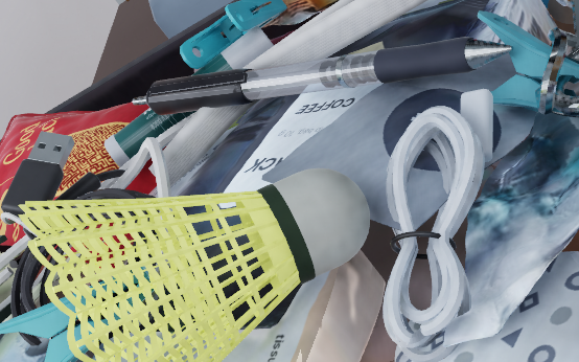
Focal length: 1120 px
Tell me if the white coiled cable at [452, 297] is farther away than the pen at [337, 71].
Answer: no
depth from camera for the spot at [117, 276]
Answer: Maybe 30.4 centimetres.
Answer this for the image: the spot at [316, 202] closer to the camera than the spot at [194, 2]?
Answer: yes
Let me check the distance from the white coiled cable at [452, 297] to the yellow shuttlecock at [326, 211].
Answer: roughly 3.6 centimetres
